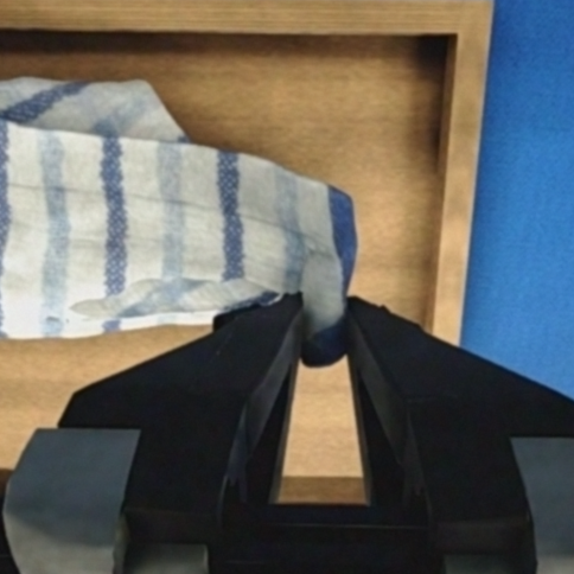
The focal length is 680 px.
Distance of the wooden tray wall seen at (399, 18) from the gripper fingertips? 0.078 meters
